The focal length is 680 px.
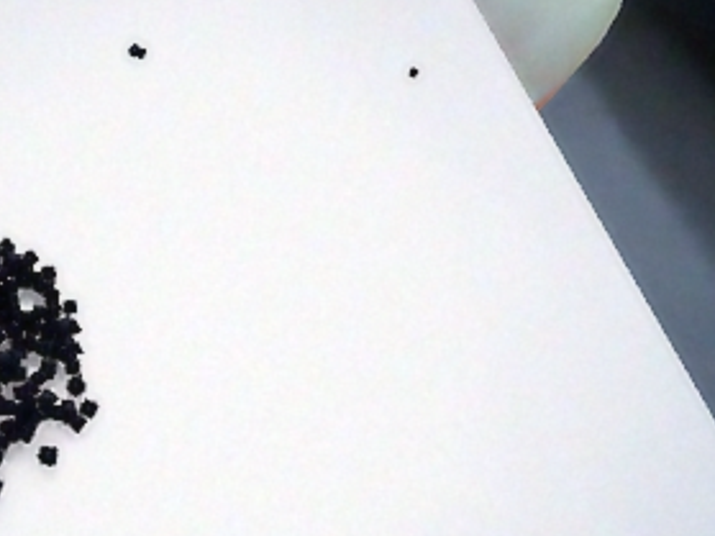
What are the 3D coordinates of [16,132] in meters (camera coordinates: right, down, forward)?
(-0.059, -0.024, 0.112)

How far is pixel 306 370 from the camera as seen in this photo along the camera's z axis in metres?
0.11

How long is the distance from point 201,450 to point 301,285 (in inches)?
1.61

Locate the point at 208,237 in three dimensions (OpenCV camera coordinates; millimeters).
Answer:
(-27, -5, 118)

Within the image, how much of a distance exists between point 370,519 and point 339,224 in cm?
6.2

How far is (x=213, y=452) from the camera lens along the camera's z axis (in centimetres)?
8.9

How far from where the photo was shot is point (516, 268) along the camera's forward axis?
0.523ft

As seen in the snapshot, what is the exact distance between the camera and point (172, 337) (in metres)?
0.10

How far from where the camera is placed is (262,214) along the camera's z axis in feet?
0.43

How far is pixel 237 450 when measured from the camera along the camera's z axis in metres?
0.09

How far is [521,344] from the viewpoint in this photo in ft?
0.46

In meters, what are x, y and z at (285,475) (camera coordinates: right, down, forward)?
(-0.010, 0.029, 0.092)

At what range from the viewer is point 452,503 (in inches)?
4.11

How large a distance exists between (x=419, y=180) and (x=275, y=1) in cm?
6.9

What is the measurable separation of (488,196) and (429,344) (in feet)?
0.19

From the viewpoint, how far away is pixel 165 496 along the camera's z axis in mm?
80
